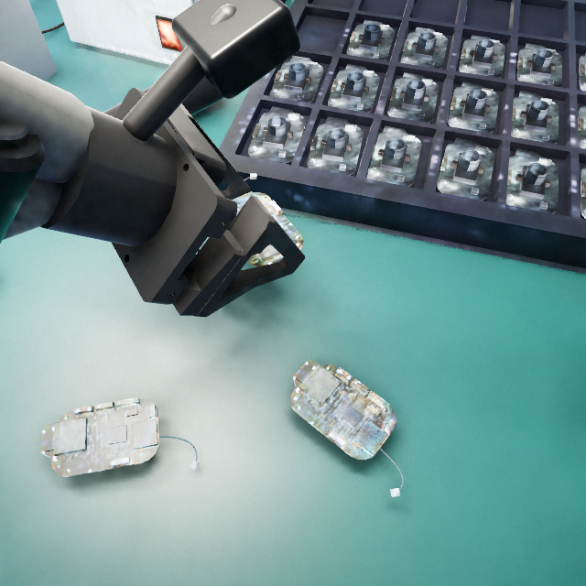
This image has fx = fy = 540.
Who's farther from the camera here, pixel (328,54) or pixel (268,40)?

pixel (328,54)

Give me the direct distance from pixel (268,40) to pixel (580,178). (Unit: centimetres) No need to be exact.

around 30 centimetres

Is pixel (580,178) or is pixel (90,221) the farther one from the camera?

pixel (580,178)

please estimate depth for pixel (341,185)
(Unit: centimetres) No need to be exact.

around 40 centimetres

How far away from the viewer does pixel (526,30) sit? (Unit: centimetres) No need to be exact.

around 53 centimetres

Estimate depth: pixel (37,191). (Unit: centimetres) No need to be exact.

around 22 centimetres

